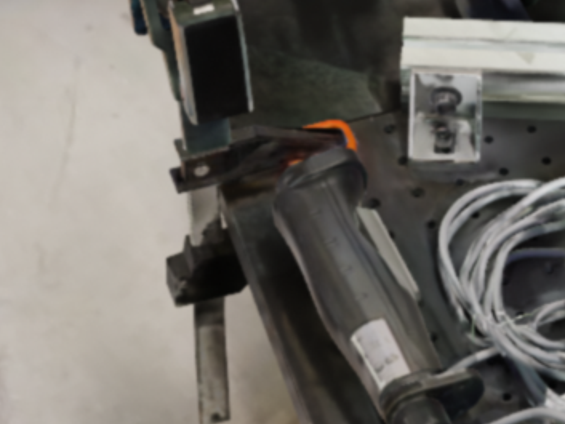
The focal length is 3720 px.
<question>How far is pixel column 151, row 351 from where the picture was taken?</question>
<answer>9.6 ft.</answer>
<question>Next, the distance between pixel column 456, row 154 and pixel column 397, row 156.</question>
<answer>0.1 ft.</answer>
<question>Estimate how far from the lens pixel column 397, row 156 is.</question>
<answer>6.9 ft.</answer>
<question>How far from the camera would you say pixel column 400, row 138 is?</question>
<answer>6.9 ft.</answer>
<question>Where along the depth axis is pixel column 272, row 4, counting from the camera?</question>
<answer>7.2 ft.</answer>
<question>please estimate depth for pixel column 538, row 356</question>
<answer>6.5 ft.</answer>
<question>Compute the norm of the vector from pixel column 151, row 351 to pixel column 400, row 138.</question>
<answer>2.8 ft.</answer>
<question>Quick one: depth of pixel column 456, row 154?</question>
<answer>6.8 ft.</answer>
